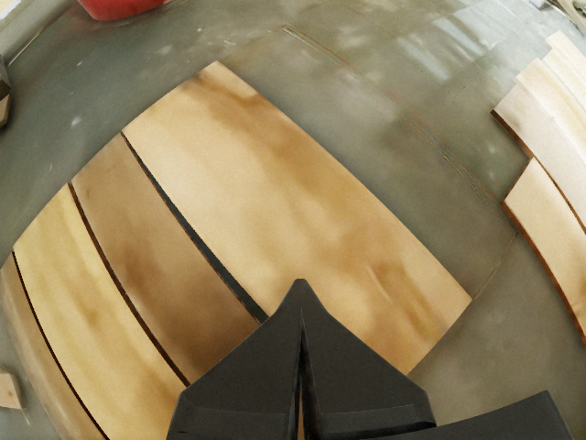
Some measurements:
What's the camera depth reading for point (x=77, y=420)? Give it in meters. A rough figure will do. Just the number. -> 0.11
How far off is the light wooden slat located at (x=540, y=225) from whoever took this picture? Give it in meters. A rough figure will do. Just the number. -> 0.14
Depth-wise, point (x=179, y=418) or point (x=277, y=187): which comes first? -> point (x=179, y=418)
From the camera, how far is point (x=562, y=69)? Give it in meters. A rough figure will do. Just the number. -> 0.18
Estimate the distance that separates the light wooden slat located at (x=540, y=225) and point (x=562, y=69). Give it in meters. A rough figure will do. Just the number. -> 0.21
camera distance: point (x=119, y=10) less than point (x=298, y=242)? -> no
